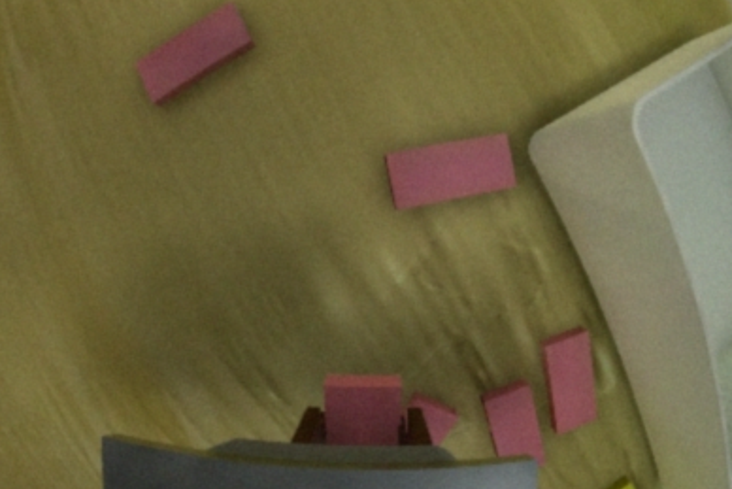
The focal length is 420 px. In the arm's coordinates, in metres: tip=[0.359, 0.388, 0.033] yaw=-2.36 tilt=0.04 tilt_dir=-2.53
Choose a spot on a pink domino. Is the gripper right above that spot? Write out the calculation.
Pink domino: at (459, 178)
Spot straight below the gripper: (363, 375)
Offset right in the picture: about 0.034 m
Offset up in the picture: about 0.076 m
Picture right, in the arm's axes = (cos(yaw), sin(yaw)) = (cos(-2.36), sin(-2.36)) = (-0.710, -0.704)
Picture up, in the arm's axes = (-sin(yaw), cos(yaw)) = (0.704, -0.710)
Move = offset right * picture right + offset up * picture up = 0.034 * (-0.710, -0.704) + 0.076 * (0.704, -0.710) = (0.029, -0.078) m
Target = tip + move = (0.359, 0.388) + (0.029, -0.078) = (0.388, 0.310) m
Length of the move = sqrt(0.029^2 + (-0.078)^2) = 0.083 m
Lined up (within 0.02 m)? 0.083 >= 0.02, so no
